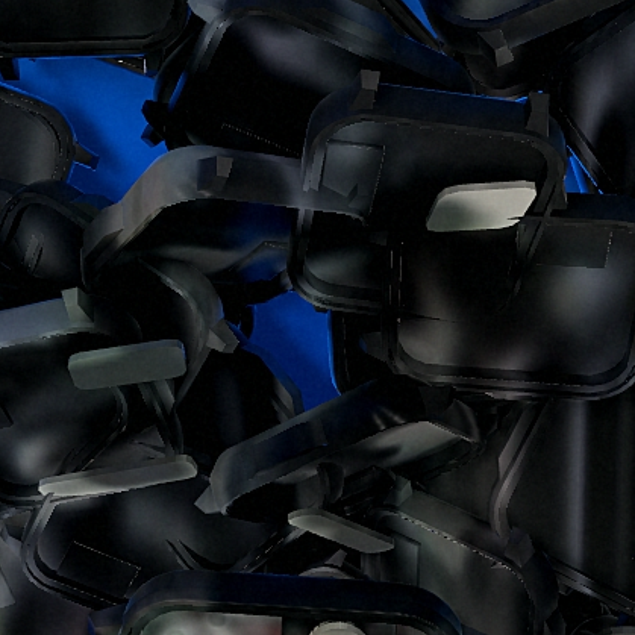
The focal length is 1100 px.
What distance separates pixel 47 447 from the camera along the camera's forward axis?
7.42 inches

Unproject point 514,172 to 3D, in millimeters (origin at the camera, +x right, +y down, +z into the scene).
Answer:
(28, -21, 160)

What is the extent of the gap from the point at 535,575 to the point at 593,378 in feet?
0.11

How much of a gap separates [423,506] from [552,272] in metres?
0.05

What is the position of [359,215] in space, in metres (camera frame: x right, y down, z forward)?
(0.006, -0.015, 0.166)

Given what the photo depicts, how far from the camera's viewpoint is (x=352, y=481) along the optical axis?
19.9cm

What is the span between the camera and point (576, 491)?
0.622 feet

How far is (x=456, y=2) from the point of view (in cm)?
16.8

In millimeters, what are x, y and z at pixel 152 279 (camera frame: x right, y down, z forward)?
(-28, -6, 183)

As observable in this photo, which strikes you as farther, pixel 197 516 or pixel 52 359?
pixel 197 516

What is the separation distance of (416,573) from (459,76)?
0.299ft

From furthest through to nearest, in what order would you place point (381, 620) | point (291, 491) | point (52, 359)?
point (291, 491), point (52, 359), point (381, 620)

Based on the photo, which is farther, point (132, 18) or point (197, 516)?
point (197, 516)

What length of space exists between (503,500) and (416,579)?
0.03 m

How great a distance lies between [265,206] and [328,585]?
61 mm

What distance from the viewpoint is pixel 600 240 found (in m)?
0.17

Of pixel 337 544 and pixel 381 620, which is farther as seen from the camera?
pixel 337 544

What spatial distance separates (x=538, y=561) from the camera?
184 mm

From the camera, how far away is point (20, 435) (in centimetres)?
18.6

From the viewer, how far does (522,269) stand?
0.559 feet

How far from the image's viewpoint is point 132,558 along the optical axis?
204mm

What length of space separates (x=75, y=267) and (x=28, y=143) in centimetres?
2.3

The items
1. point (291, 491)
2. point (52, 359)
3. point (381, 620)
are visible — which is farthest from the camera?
point (291, 491)
